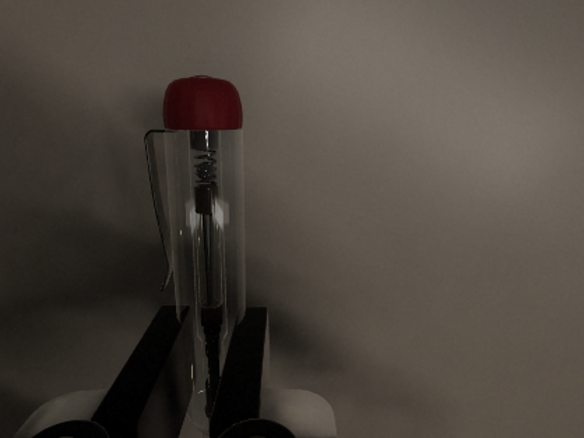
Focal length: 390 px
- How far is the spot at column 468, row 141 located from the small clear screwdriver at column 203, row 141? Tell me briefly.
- ~9.6 cm
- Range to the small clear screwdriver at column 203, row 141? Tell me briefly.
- Maybe 6.9 cm.
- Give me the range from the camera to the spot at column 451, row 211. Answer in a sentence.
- I'd say 13.6 cm.
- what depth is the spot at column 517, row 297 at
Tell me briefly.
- 14.5 cm from the camera.
